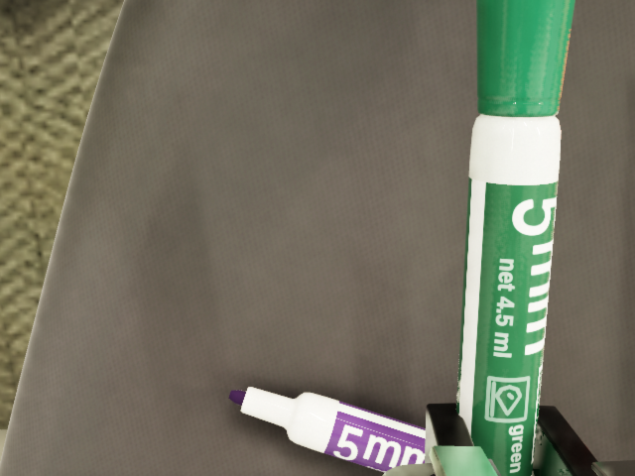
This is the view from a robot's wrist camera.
z offset the purple marker at pixel 377,447 from the green marker at pixel 508,294:
8.5 centimeters
the spot at pixel 277,144 camera distance:
23.2 centimeters
range to the spot at pixel 458,458:
11.6 centimeters
